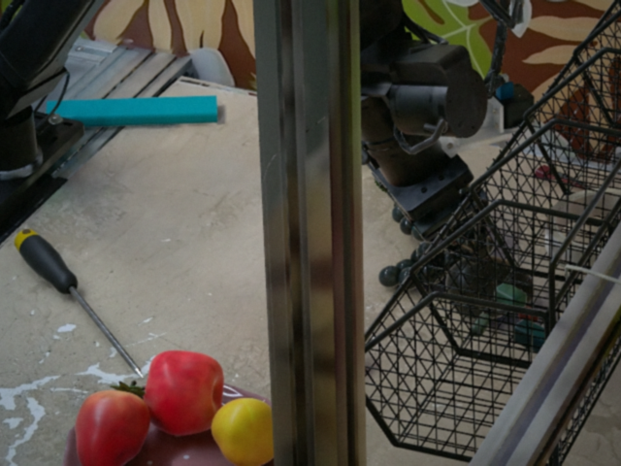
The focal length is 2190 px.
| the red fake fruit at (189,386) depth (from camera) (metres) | 1.8 |
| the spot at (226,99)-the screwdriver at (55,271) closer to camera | screwdriver at (55,271) |
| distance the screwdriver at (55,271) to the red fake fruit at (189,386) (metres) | 0.3 |
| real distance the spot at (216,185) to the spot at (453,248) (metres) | 0.4 |
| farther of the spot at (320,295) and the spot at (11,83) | spot at (11,83) |
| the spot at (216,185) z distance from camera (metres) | 2.2 |
